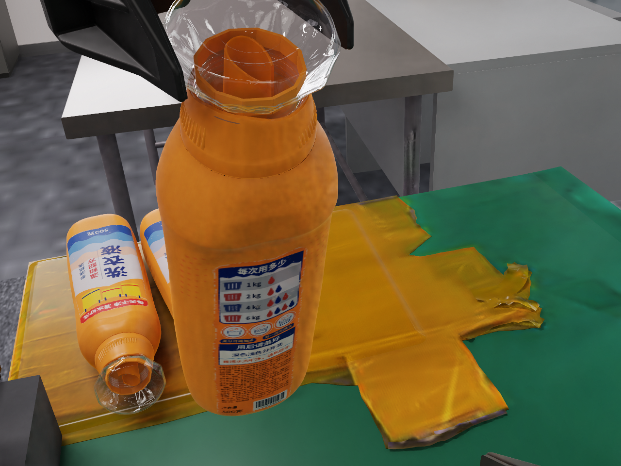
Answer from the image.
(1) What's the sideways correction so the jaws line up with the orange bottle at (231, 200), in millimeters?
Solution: The sideways correction needed to align the end effector with the orange bottle at (231, 200) is 30 millimeters left.
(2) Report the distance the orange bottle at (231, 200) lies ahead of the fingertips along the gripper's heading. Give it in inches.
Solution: The approach-axis offset between the TCP and the orange bottle at (231, 200) is 5.1 inches.
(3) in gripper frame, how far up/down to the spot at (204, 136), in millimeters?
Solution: In the tool frame, the vertical correction needed to align with the spot at (204, 136) is 32 millimeters up.
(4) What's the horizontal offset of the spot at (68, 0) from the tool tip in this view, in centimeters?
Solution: For the fingers to line up with the spot at (68, 0), the hand should shift 9.2 centimeters left.
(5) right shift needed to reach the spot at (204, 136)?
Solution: No.
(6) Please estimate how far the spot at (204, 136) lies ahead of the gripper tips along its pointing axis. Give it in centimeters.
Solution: For the fingertips to be even with the spot at (204, 136), the arm must advance 13.3 centimeters.
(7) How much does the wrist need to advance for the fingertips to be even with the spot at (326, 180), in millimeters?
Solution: The gripper's remaining advance to be level with the spot at (326, 180) is 152 millimeters.
